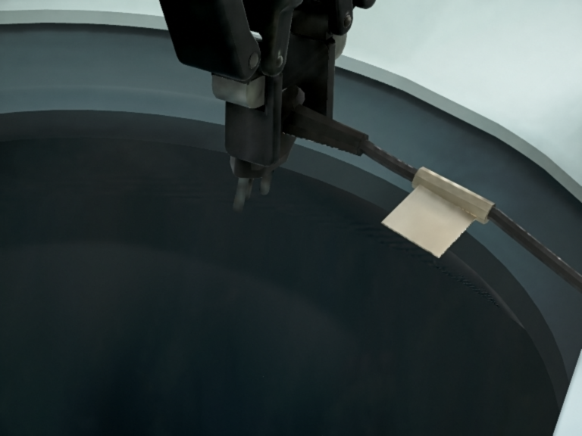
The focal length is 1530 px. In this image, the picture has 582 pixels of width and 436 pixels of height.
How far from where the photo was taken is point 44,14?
855 mm

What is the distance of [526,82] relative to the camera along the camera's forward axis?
823 millimetres

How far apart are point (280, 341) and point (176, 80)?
190 millimetres

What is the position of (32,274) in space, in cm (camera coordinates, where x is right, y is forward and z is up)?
(-15.8, 93.3, -3.4)

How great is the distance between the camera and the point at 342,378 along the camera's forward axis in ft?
3.126

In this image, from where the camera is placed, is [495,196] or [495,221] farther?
[495,196]

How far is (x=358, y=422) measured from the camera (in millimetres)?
961

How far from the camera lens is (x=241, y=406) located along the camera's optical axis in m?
0.994

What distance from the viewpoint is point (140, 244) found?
0.938 meters

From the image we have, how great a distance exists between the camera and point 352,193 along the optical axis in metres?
0.841

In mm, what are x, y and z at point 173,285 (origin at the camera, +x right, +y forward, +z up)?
(-73, 954, -42)

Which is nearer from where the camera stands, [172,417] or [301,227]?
[301,227]

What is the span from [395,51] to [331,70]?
27.5cm

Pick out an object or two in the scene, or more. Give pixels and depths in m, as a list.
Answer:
- power plug (348,137): 0.561 m

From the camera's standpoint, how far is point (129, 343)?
3.200 ft

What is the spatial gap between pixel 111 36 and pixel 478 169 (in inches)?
8.80

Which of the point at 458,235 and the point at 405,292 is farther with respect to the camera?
the point at 405,292

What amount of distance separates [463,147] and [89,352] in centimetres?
29.5
